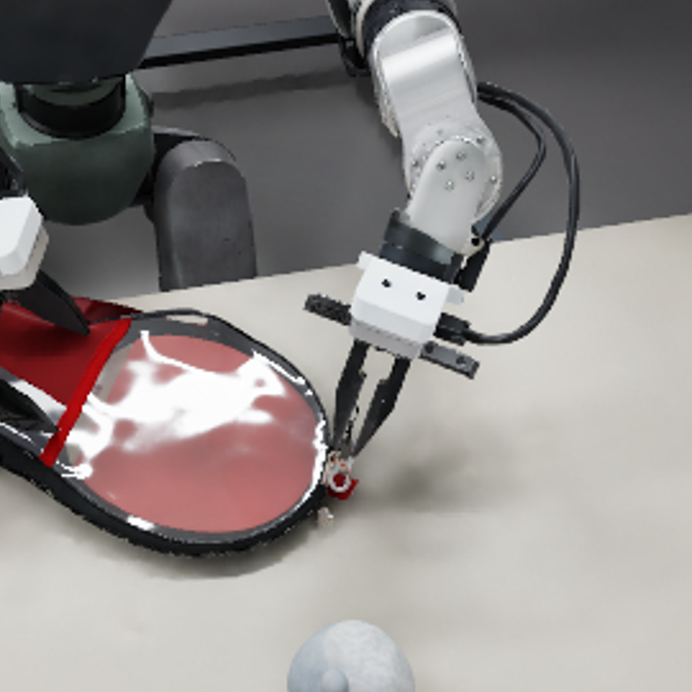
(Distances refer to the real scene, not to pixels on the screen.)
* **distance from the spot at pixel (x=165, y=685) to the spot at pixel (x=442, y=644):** 17.4 centimeters.
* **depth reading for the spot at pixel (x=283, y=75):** 216.2 centimeters.
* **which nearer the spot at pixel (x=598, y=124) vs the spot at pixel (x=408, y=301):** The spot at pixel (x=408, y=301).
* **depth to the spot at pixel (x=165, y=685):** 57.6 centimeters.
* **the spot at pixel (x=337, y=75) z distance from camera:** 218.8 centimeters.
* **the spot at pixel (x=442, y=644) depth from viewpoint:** 62.1 centimeters.
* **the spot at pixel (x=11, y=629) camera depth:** 58.2 centimeters.
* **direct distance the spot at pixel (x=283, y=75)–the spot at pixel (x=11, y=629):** 173.0 centimeters.
